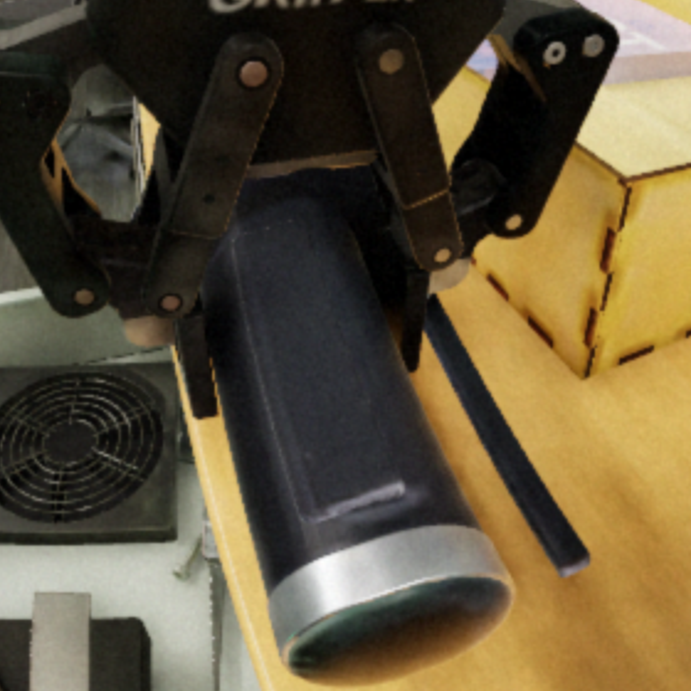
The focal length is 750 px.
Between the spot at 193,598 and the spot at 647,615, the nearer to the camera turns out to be the spot at 647,615.
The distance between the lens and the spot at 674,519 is two hundred one millimetres.
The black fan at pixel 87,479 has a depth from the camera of three hundred ninety-nine millimetres.
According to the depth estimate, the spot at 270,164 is one hundred forty-nine millimetres from the camera.
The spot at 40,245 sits one hundred forty-one millimetres from the camera.
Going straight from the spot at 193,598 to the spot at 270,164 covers two hundred sixty-eight millimetres.
